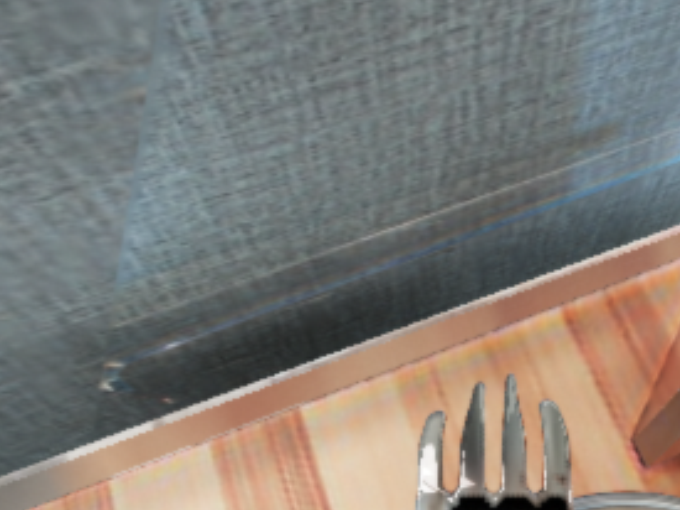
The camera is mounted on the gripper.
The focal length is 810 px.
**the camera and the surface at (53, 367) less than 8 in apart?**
No.

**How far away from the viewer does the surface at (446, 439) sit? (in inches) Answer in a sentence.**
The surface at (446, 439) has a depth from the camera of 10.2 in.

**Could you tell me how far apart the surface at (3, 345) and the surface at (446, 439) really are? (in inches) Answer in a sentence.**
The distance separating the surface at (3, 345) and the surface at (446, 439) is roughly 6.3 in.

